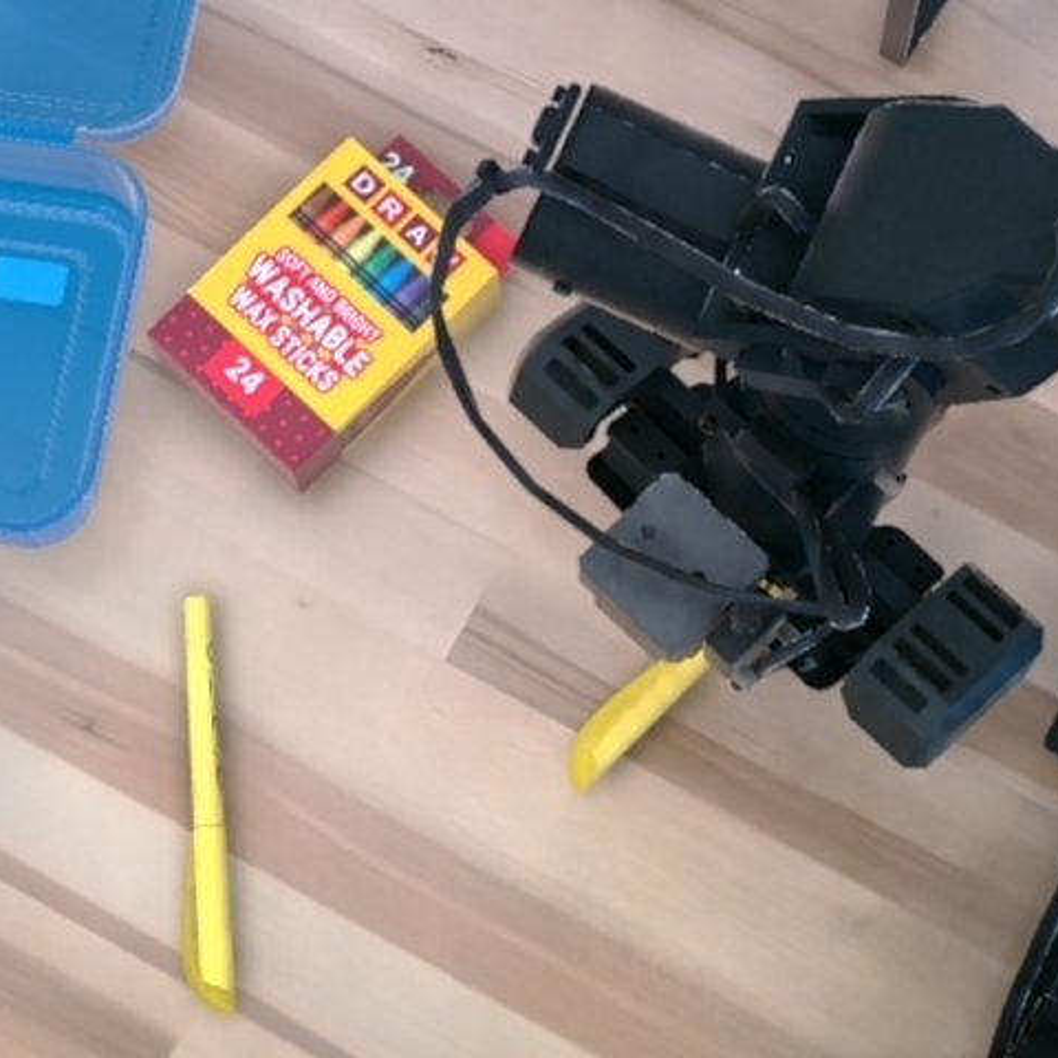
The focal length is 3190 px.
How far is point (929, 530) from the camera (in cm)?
107.3
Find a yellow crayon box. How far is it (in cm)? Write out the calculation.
Position in the image: (355, 344)
Opposite edges: (259, 222), (416, 383)
Size in pixels = √((416 − 259)² + (383 − 222)²) = 225 px
Actual size ≈ 7.5 cm
Depth = focal length × actual size ÷ size in pixels = 3190 × 7.5 ÷ 225 = 106.3 cm
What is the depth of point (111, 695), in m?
1.06
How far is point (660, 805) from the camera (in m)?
1.05
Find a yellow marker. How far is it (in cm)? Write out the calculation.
Position in the image: (206, 704)
Opposite edges: (195, 595), (209, 826)
Size in pixels = √((209 − 195)² + (826 − 595)²) = 231 px
Actual size ≈ 7.8 cm
Depth = focal length × actual size ÷ size in pixels = 3190 × 7.8 ÷ 231 = 107.7 cm
